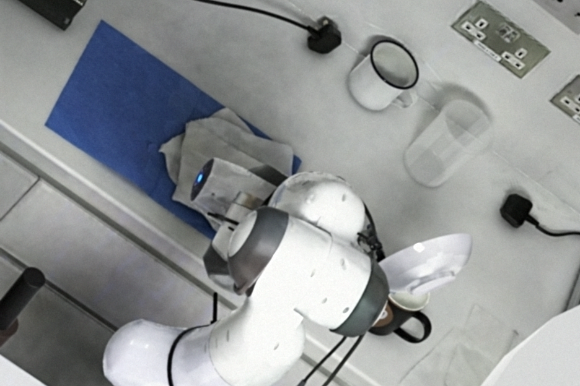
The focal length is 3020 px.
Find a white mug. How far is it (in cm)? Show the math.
Location: (373, 75)
Endpoints: (383, 39), (383, 108)
Size in pixels = 108 - 39 = 69 px
Actual size ≈ 11.2 cm
Distance from the camera = focal length * actual size / size in pixels = 3020 * 11.2 / 69 = 490.2 cm
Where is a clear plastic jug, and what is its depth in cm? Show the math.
Location: (453, 134)
Endpoints: (407, 169), (485, 115)
Size in pixels = sqrt((485 - 407)^2 + (169 - 115)^2) = 95 px
Actual size ≈ 15.4 cm
Distance from the camera = focal length * actual size / size in pixels = 3020 * 15.4 / 95 = 489.6 cm
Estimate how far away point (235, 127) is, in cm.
468.3
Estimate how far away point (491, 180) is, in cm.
497.6
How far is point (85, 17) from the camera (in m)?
4.641
